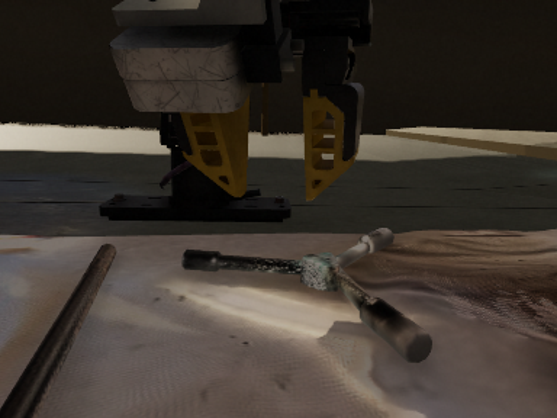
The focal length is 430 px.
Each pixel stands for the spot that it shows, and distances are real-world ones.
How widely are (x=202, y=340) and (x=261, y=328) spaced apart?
0.101 ft

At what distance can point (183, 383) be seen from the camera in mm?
170

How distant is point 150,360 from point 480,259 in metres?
0.268

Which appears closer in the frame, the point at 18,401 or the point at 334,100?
the point at 18,401

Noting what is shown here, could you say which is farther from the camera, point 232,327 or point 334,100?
point 232,327

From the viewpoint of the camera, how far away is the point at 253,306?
24.8cm

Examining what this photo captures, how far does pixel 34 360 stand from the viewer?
171 mm

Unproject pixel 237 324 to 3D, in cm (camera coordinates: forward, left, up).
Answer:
(22.6, 2.1, -6.0)

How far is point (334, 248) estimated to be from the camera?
1.183ft

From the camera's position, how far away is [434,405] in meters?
0.162

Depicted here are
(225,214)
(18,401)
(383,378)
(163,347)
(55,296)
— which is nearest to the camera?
(18,401)

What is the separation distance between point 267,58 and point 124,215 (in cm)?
35.6

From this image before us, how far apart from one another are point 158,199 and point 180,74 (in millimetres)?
375

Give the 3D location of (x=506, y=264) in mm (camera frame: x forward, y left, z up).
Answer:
(325, -180, -44)

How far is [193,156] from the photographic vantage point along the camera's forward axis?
0.233 m

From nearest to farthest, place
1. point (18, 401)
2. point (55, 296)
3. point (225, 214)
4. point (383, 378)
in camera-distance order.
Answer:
point (18, 401) → point (383, 378) → point (55, 296) → point (225, 214)

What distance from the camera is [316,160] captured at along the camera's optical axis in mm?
233

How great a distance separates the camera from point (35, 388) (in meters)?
0.155

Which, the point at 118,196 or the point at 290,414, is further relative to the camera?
the point at 118,196

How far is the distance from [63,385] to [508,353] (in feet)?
0.628

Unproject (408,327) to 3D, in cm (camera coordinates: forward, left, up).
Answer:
(18.9, -5.8, -5.3)

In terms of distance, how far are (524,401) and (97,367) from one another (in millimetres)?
175

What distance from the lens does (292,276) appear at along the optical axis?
296 millimetres
